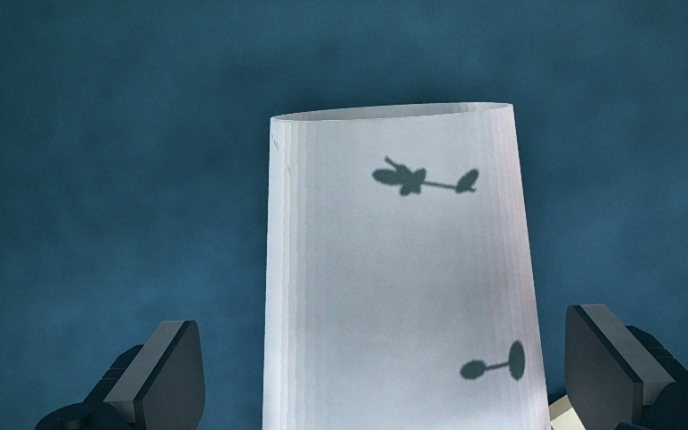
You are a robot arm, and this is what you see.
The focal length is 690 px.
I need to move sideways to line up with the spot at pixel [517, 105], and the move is 3.5 centimeters right.
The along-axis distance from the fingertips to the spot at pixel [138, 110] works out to 3.8 centimeters.
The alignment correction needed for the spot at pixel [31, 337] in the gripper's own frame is 10.2 centimeters left and 1.9 centimeters down.
